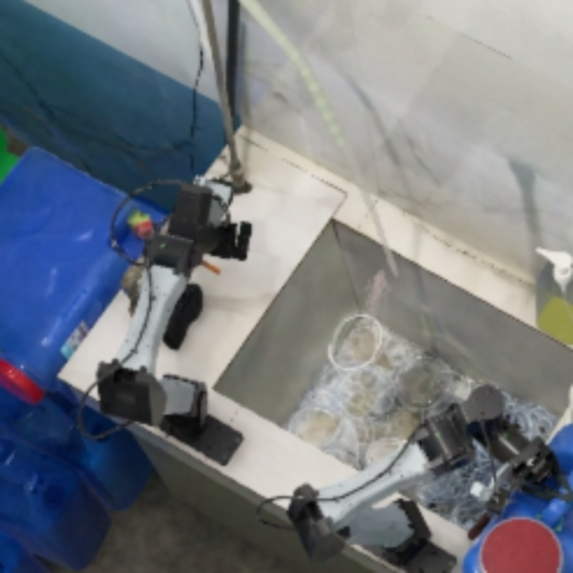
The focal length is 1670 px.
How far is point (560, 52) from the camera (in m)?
2.400
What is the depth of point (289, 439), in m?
3.083
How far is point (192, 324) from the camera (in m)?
3.177
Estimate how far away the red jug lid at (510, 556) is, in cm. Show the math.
True size ~ 11.4 cm
Edge pixels: (482, 556), (558, 556)
Size in pixels = 558 - 482 = 76 px
Depth = focal length * true size / size in pixels = 1670 * 11.4 / 76 = 250.5 cm
